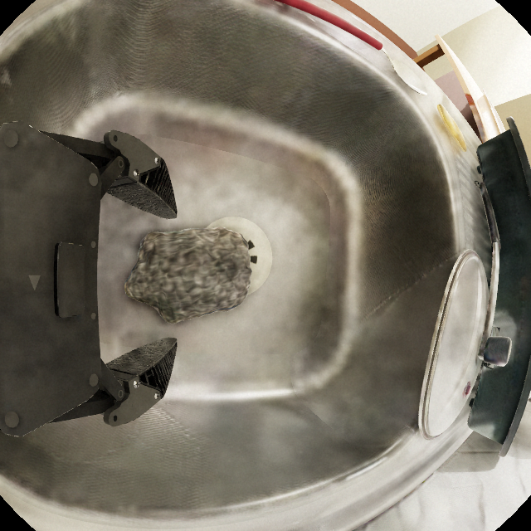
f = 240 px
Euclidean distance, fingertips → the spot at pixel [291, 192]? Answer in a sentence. Distance from the claw tips to the spot at pixel [291, 192] is estimated at 0.155 meters.
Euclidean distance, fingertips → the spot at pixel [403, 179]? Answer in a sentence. Distance from the claw tips to the spot at pixel [403, 179] is estimated at 0.262 meters.
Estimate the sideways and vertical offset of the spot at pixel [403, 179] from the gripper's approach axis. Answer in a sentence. To center the spot at pixel [403, 179] on the tool axis, the gripper moves 0.229 meters to the right and 0.113 meters up.
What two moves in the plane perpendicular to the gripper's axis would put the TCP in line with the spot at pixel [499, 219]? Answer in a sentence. The sideways and vertical offset from the gripper's axis to the spot at pixel [499, 219] is 0.383 meters to the right and 0.073 meters up.
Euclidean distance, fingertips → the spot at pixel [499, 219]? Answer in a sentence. Distance from the claw tips to the spot at pixel [499, 219] is estimated at 0.393 meters.
